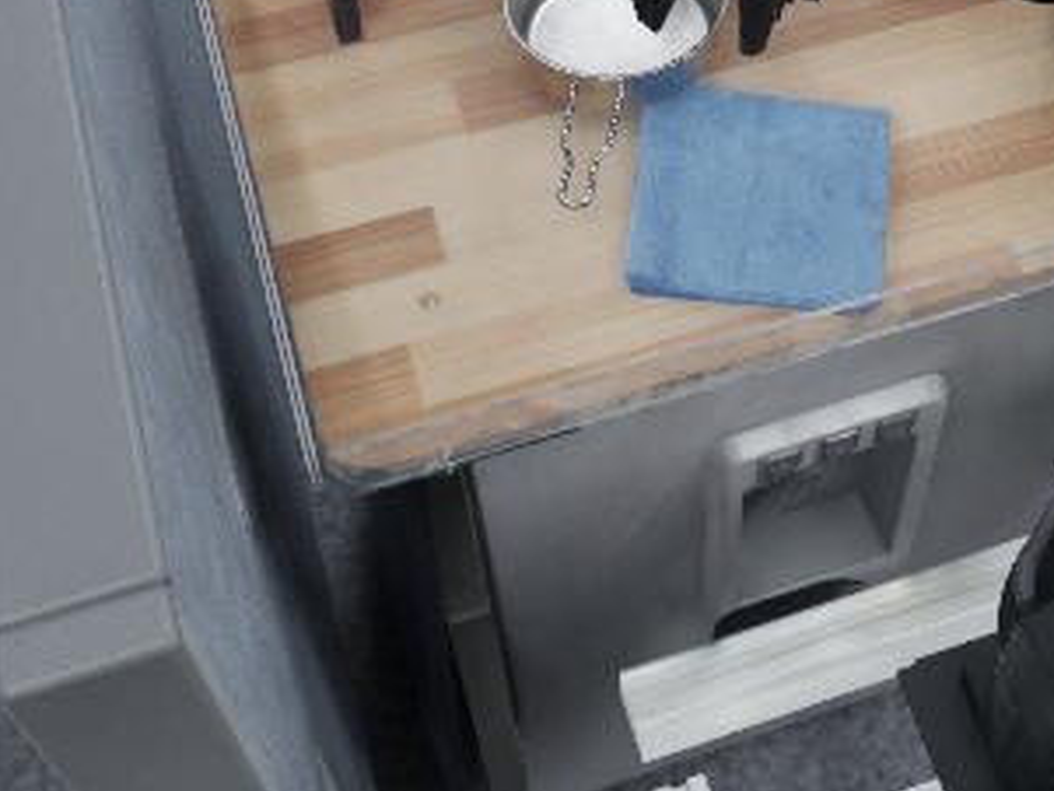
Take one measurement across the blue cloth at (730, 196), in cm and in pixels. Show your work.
True size ≈ 10.7 cm
Endpoints: (633, 186), (885, 213)
Apparent size = sqrt((885 - 633)^2 + (213 - 186)^2) = 253 px
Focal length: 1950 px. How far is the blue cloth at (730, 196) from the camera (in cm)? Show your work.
Depth = focal length * true size / apparent size = 1950 * 10.7 / 253 = 82.5 cm
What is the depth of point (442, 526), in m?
1.08
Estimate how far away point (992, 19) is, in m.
0.90
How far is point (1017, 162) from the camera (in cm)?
85.1
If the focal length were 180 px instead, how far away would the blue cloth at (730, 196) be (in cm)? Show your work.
Depth = focal length * true size / apparent size = 180 * 10.7 / 253 = 7.6 cm
